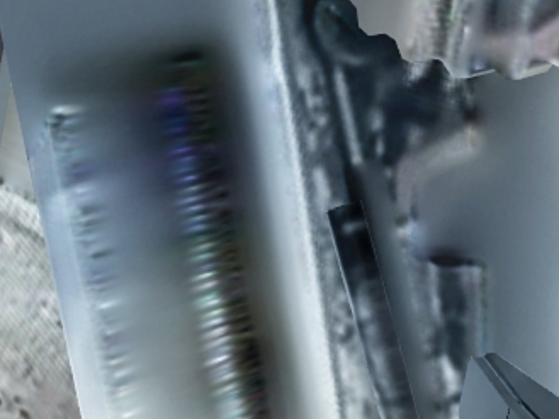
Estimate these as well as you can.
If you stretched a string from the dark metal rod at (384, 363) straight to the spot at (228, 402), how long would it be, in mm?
Roughly 38 mm.
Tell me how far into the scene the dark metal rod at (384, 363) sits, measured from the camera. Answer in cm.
28.8 cm or so.
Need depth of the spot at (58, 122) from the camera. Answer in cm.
It's 27.6 cm away.
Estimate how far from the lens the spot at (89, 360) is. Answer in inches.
The spot at (89, 360) sits about 11.1 in away.
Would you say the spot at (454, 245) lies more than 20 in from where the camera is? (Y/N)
N.
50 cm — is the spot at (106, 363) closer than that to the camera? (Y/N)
Y.
